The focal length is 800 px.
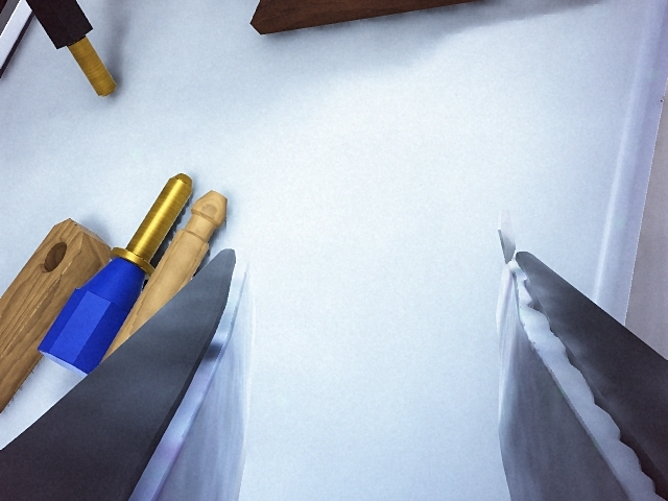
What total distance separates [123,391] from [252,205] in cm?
17.2

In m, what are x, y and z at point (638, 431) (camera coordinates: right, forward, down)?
(0.021, 0.055, 0.012)

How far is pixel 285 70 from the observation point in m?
0.25

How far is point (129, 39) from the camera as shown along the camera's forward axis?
0.32m

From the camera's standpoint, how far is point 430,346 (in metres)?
0.17

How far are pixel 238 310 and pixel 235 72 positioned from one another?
20.4 centimetres

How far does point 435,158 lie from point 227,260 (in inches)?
4.95

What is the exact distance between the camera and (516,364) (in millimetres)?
71

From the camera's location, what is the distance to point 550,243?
0.17 metres

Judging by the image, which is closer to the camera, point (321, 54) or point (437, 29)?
point (437, 29)

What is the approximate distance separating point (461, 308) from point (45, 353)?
117 mm

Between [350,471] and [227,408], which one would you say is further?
[350,471]

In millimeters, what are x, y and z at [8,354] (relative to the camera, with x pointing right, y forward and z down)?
(-99, 245, 32)

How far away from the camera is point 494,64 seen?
0.20 m

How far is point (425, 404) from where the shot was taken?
0.550 feet

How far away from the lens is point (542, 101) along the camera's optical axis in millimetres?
186

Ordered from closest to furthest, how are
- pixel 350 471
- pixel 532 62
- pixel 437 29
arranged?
1. pixel 350 471
2. pixel 532 62
3. pixel 437 29

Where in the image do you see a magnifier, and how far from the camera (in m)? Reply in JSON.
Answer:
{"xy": [51, 14], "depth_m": 0.282}
